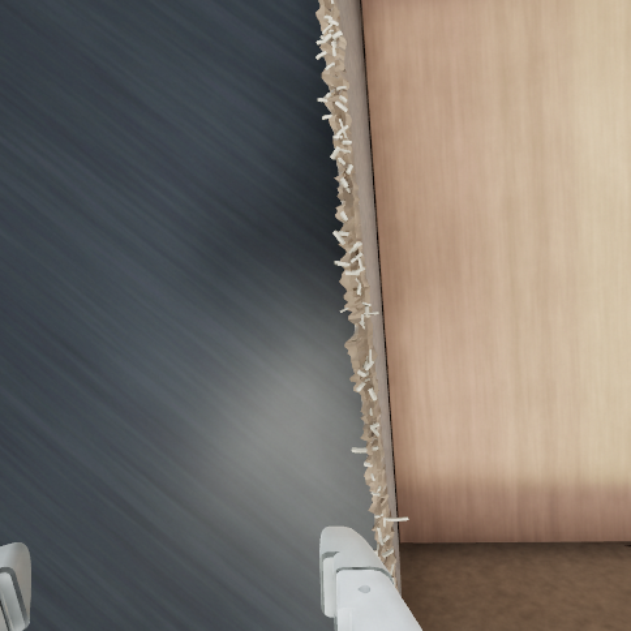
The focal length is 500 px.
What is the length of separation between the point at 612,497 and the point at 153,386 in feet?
0.460

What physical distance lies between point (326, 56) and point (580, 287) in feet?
0.290

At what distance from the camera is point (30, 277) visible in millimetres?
165

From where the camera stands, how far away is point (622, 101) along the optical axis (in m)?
0.122

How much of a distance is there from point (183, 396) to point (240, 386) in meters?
0.020

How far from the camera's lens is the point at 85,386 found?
0.168 metres

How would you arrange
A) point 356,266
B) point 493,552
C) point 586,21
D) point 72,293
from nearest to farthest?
1. point 356,266
2. point 586,21
3. point 493,552
4. point 72,293

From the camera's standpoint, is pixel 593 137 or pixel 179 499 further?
pixel 179 499

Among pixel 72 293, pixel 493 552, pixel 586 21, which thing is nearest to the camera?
pixel 586 21

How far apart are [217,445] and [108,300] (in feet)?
0.192

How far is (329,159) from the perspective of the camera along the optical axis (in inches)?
5.67

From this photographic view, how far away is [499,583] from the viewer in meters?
0.128

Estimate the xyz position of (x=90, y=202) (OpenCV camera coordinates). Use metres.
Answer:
(-0.071, -0.036, 0.158)

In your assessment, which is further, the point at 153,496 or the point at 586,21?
the point at 153,496

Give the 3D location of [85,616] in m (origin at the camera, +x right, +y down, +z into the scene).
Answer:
(-0.081, 0.106, 0.181)

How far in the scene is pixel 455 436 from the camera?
5.58 inches

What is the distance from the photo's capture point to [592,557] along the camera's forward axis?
0.134 metres

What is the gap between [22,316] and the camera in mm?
168

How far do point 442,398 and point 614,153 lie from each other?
78mm

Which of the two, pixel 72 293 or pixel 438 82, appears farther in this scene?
pixel 72 293

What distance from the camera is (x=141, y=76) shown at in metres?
0.150

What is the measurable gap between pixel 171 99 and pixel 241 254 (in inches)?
2.01

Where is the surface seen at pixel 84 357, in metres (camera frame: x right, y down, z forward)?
(-0.076, 0.014, 0.166)
